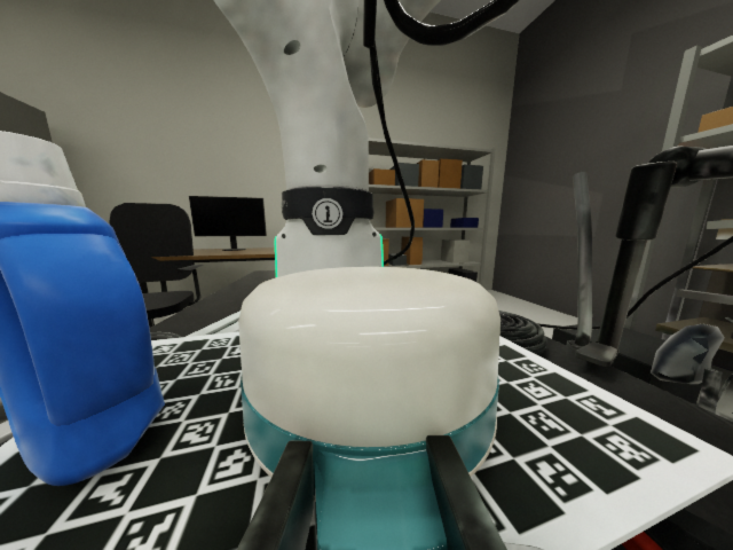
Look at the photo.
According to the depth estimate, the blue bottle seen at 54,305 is 0.07 m from the camera.
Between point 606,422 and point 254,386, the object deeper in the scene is point 606,422.
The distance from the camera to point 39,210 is 0.08 m.
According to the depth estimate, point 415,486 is 0.06 m from the camera.
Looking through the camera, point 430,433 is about 0.07 m away.
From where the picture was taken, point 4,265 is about 0.07 m away.
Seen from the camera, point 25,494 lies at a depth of 0.08 m.
